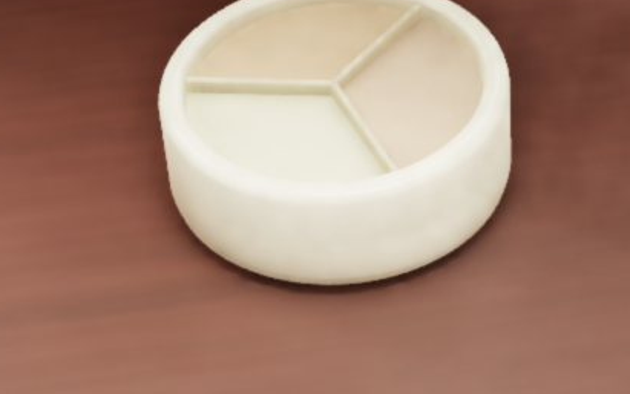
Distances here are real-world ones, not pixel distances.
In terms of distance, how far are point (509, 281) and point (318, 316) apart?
0.080 feet

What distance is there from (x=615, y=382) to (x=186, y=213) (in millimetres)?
59

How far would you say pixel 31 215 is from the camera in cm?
29.4

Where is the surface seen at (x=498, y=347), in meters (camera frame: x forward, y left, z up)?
(0.271, -0.022, -0.018)

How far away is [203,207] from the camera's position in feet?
0.918

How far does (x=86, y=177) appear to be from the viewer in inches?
11.79

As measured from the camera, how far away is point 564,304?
0.276 metres

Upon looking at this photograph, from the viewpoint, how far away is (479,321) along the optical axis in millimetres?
275

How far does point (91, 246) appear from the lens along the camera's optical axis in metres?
0.289

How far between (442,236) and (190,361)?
0.035 metres

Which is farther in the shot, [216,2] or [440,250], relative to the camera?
[216,2]

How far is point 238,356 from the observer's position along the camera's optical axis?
10.75 inches

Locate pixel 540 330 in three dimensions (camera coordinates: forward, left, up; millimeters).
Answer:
(273, -27, -16)

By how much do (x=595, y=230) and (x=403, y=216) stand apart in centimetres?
2.8

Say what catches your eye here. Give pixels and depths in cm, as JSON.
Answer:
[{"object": "round makeup compact", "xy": [394, 98], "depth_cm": 28.1}]

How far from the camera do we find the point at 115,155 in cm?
30.2

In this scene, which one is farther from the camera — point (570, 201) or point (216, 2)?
point (216, 2)
